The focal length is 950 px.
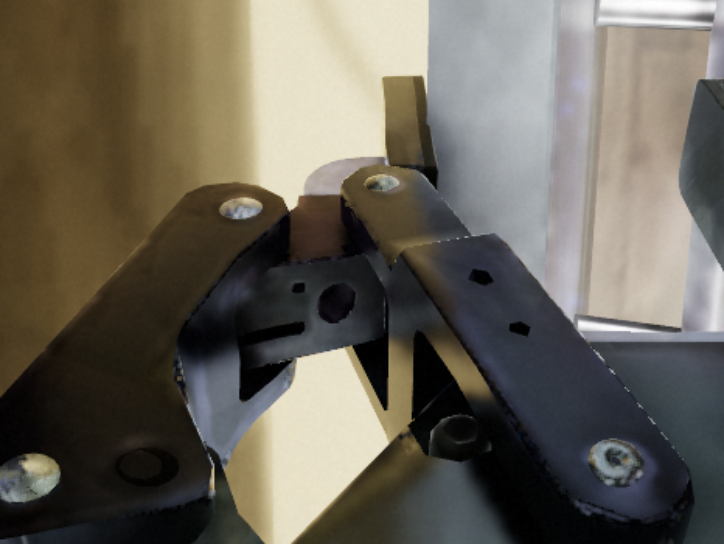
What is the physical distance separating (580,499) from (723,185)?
0.10 meters

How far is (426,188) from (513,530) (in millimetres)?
55

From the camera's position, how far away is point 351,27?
26.8cm

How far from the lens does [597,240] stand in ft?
3.34

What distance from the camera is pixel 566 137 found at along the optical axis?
15.9cm

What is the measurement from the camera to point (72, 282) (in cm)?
32.3

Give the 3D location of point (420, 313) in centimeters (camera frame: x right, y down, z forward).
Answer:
(0.6, 0.4, 9.8)

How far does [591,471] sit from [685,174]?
106 mm

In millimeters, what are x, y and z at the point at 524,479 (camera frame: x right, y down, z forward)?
(13, 17, 79)

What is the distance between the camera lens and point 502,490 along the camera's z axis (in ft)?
0.27

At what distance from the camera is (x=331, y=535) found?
7.8cm

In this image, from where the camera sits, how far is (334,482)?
316mm

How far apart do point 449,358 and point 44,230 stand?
0.836 feet

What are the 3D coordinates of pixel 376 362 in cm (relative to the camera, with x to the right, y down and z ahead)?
(0.2, 1.2, 12.9)

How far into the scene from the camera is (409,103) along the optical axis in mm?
149

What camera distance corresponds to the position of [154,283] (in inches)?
4.12
